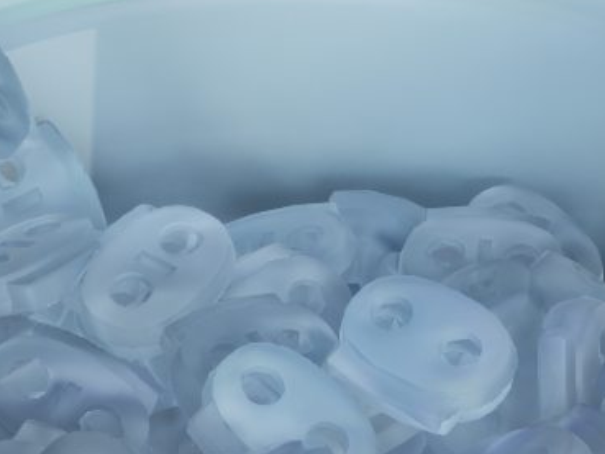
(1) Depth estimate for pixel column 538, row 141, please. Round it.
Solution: I'd say 41 cm.
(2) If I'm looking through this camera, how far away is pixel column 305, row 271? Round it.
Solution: About 37 cm.
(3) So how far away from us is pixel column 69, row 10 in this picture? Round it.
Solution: I'd say 40 cm.
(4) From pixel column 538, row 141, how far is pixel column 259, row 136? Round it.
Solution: About 4 cm apart.
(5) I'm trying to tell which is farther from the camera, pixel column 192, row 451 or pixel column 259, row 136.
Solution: It's pixel column 259, row 136.
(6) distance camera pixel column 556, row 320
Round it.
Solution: 37 cm.
